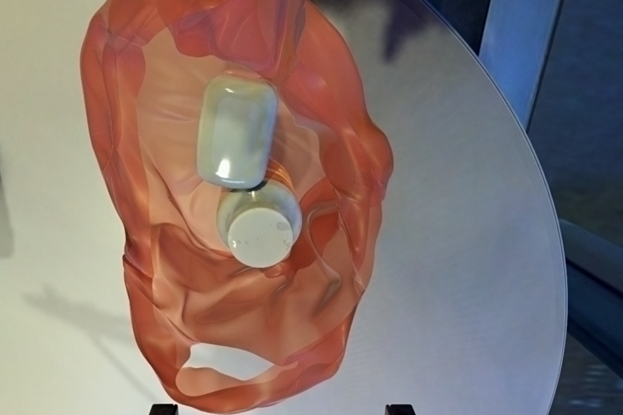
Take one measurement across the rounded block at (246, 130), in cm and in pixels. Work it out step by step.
True span ≈ 4.1 cm
Opposite edges: (198, 122), (273, 135)
Span in the image = √((273 − 198)² + (135 − 122)²) = 76 px
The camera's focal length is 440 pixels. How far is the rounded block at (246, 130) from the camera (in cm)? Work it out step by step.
Distance = focal length × true span / span in the image = 440 × 4.1 / 76 = 23.7 cm
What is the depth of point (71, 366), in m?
0.407
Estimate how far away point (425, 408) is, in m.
0.445
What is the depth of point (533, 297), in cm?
40.5
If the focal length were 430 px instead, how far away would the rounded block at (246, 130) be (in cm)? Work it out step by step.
Distance = focal length × true span / span in the image = 430 × 4.1 / 76 = 23.2 cm
